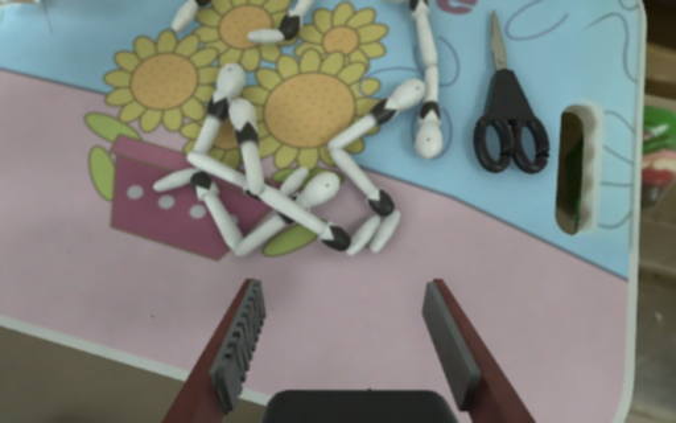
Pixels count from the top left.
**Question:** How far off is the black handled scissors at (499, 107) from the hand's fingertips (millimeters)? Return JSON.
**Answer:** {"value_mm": 174}

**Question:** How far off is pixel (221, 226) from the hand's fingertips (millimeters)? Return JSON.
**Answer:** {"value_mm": 100}

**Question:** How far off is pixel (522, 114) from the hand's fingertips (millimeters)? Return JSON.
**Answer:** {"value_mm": 181}

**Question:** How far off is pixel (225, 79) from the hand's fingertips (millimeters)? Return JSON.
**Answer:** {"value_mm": 168}

